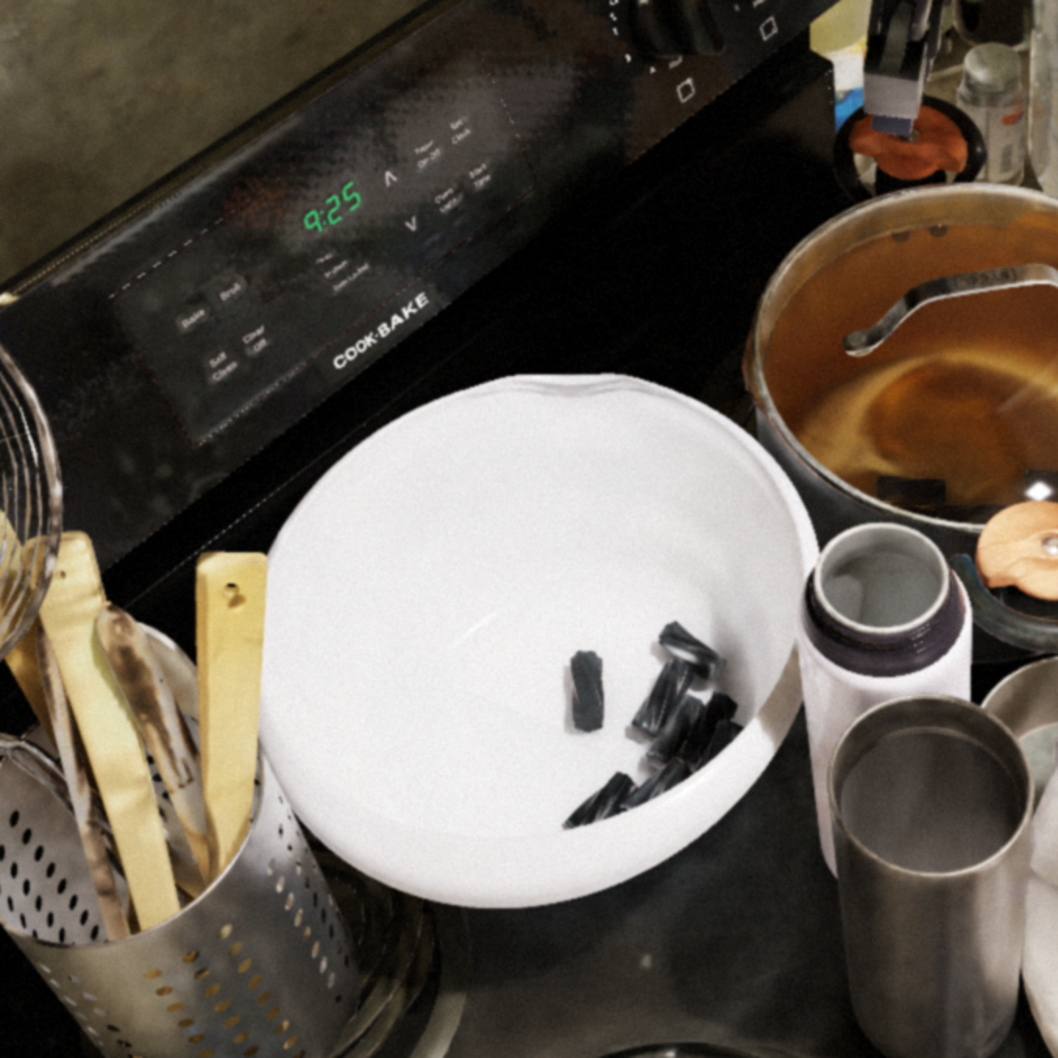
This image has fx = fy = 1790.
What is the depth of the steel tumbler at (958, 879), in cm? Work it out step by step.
True span ≈ 7.4 cm
Edge pixels: (838, 879), (1026, 879)
Apparent span = 1026 − 838 = 188 px
Depth = focal length × true span / apparent span = 1790 × 7.4 / 188 = 70.5 cm
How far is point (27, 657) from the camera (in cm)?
73.8
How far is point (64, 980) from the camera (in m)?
0.709
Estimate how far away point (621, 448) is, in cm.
96.2
